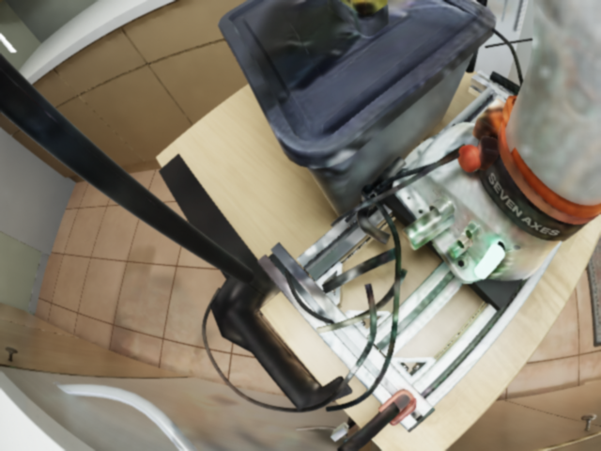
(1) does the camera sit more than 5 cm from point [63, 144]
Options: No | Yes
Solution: Yes
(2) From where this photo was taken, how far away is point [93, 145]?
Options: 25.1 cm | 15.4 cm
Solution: 15.4 cm
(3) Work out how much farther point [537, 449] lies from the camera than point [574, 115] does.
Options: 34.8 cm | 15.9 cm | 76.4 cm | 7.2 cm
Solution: 15.9 cm
